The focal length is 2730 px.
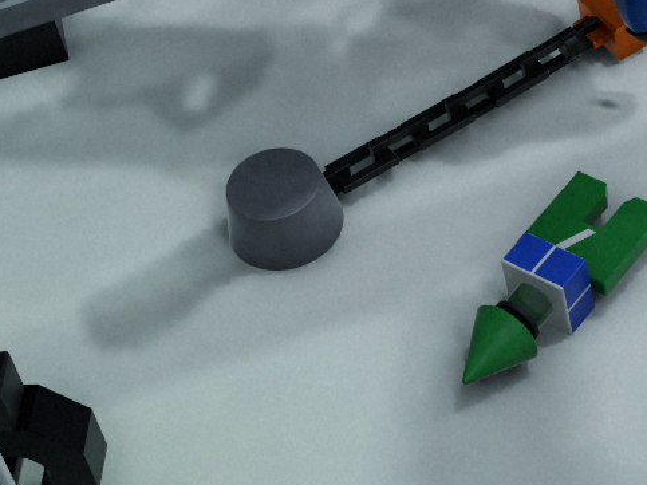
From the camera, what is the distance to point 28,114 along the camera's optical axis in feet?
2.937

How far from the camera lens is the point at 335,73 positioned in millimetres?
880

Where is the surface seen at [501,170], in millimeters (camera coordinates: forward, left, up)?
(839, -55, 22)

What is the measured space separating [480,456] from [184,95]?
182mm

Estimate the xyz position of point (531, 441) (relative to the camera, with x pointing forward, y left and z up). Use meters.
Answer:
(0.771, -0.059, -0.056)

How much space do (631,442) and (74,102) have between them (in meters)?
0.236

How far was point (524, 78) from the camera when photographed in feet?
2.792

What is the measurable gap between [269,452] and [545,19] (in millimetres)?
182

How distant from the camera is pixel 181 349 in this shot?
81.8 cm

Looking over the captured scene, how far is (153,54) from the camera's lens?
90.2 centimetres

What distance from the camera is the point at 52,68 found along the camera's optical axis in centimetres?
90.7

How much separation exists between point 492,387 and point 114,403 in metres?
0.113

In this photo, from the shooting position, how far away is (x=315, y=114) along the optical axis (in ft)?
2.855

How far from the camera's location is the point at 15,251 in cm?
85.7
